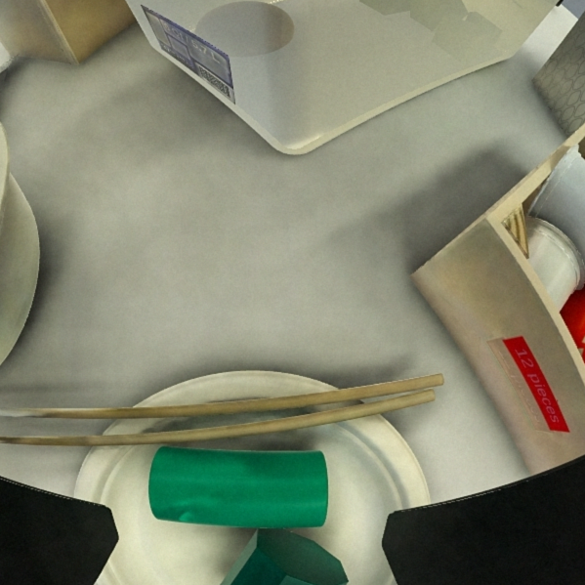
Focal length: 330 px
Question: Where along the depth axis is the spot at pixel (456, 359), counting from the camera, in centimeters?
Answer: 13.8 cm

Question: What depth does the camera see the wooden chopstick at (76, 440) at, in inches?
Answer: 3.8 in

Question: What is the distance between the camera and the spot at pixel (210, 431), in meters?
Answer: 0.103 m

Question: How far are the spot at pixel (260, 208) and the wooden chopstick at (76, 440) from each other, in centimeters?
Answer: 12.7 cm

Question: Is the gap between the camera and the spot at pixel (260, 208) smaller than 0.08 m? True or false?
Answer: false

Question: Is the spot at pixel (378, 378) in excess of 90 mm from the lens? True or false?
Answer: true

